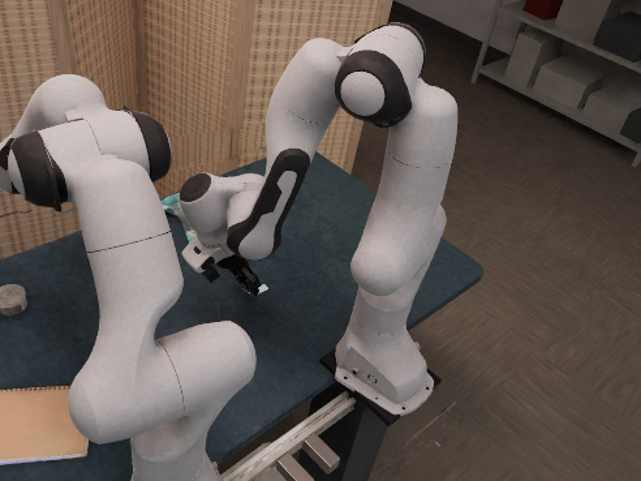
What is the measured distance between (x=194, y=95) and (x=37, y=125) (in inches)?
55.42

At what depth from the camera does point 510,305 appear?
2.68 metres

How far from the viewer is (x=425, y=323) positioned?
99.39 inches

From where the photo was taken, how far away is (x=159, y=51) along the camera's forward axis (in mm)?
2300

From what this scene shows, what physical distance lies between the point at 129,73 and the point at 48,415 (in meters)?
1.51

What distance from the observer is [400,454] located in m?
2.06

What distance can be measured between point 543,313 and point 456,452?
0.86 metres

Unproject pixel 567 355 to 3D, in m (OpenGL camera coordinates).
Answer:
(0.983, -0.456, -2.505)

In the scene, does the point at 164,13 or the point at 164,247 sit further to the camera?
the point at 164,13

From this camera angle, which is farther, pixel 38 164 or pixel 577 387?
pixel 577 387

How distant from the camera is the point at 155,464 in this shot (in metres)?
0.90

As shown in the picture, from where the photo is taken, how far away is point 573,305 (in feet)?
8.98

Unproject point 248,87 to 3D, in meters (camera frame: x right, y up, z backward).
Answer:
(-0.248, 0.524, -2.164)

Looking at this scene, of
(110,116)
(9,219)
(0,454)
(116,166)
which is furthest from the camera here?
(9,219)

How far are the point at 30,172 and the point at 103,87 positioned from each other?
4.617 feet

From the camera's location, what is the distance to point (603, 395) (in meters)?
2.37

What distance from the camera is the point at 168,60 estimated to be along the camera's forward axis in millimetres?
2293
